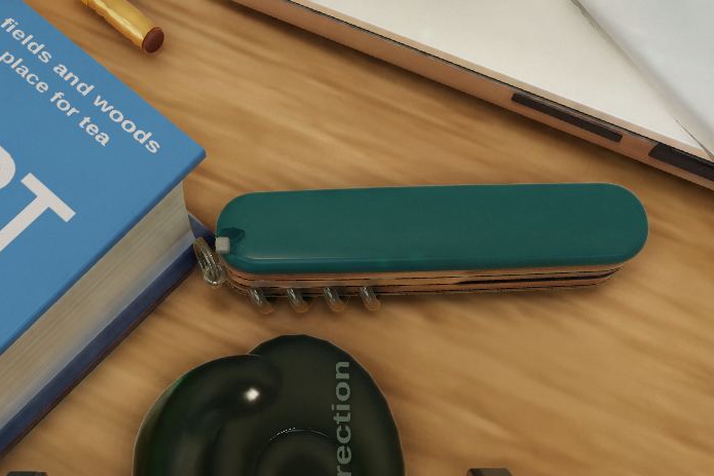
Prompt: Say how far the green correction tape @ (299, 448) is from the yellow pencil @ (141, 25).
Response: About 11.0cm

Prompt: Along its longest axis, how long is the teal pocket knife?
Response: About 9.0cm

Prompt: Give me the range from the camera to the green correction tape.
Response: About 14.1cm

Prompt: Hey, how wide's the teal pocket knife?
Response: About 2.3cm

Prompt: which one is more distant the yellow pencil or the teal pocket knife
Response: The yellow pencil

